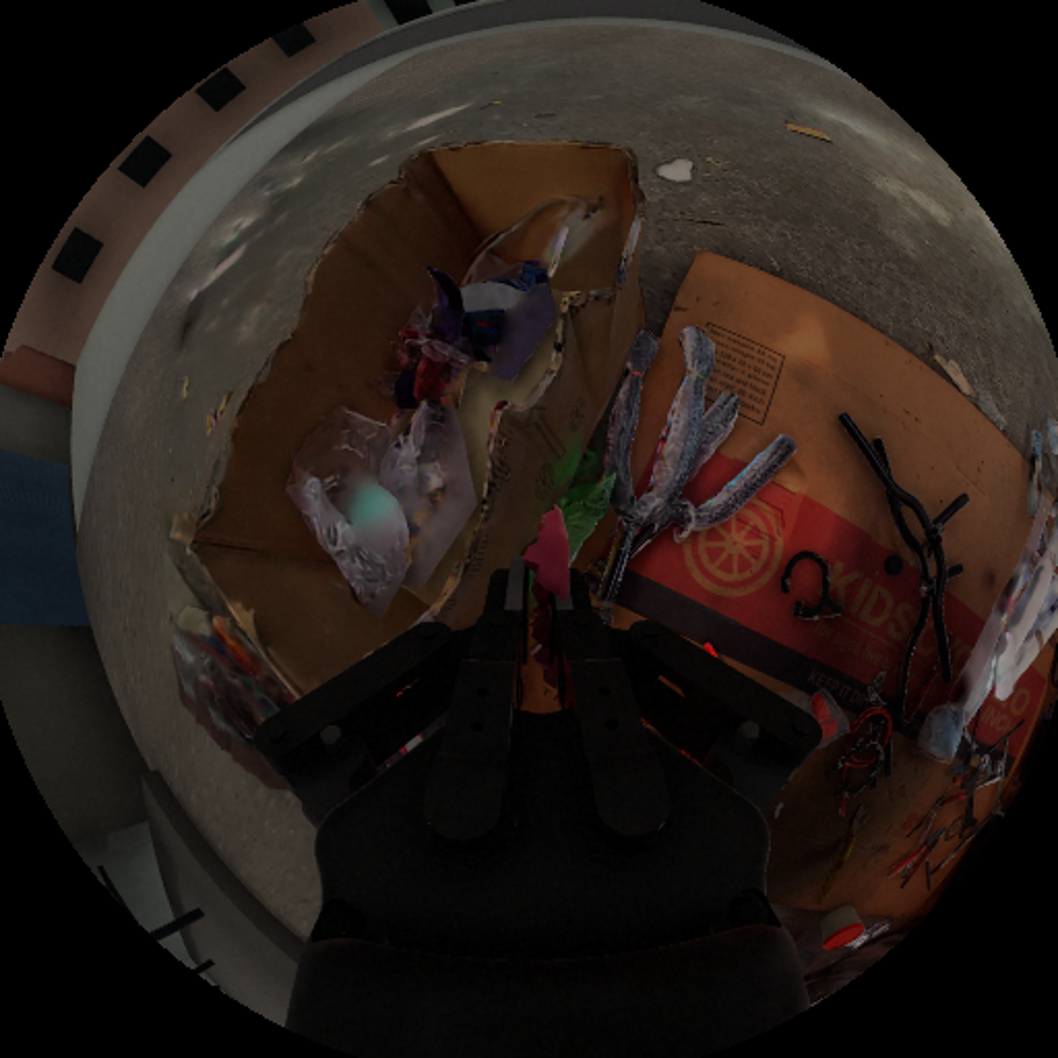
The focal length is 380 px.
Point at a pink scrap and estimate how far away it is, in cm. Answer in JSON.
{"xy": [542, 552], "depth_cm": 11.9}
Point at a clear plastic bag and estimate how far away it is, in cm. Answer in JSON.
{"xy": [372, 532], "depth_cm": 43.8}
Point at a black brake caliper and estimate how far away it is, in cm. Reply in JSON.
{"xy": [827, 600], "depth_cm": 47.4}
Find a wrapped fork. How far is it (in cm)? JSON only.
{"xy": [709, 513], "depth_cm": 51.8}
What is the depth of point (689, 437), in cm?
51.3
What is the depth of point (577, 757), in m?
0.064
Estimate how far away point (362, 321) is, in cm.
45.5
